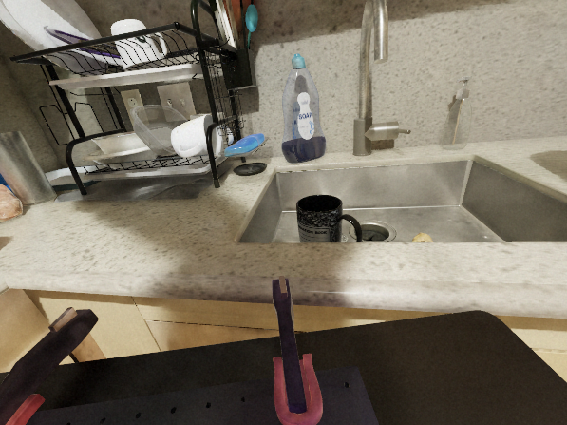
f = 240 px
1. need distance the dish soap bottle at [302, 116] to the sink faucet at [381, 32]
I need it in inches.
10.4 inches
2. Depth estimate for the sink faucet at [381, 32], please. I need it in inches.
16.8 inches
3. I'd like the distance from the camera to the point at [536, 138]. I need it in inches.
26.8 inches
4. Estimate depth: the clear plastic container at [153, 130]. I need it in inches.
25.7 inches
